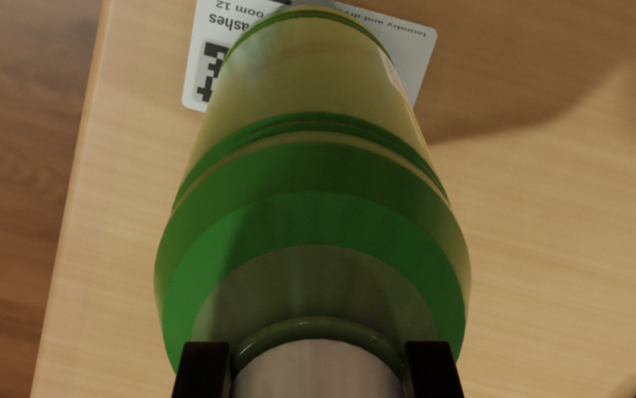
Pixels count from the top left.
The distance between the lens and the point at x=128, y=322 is 14.0 inches.
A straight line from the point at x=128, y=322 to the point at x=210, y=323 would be 8.8 inches long.
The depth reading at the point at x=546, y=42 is 12.1 inches.
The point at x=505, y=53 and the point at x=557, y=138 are 1.6 inches apart.
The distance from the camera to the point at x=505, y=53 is 12.1 inches.
